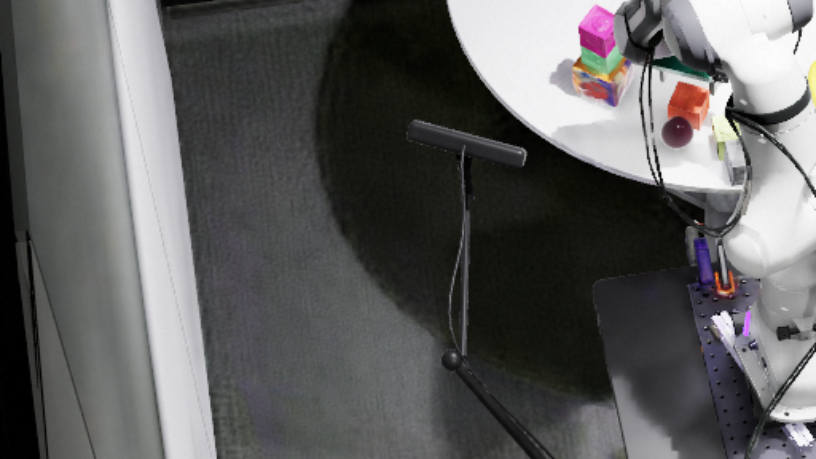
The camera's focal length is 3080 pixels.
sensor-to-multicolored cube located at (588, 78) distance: 5.11 metres
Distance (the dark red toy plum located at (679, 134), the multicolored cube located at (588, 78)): 0.18 metres
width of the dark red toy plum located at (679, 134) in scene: 0.05 metres
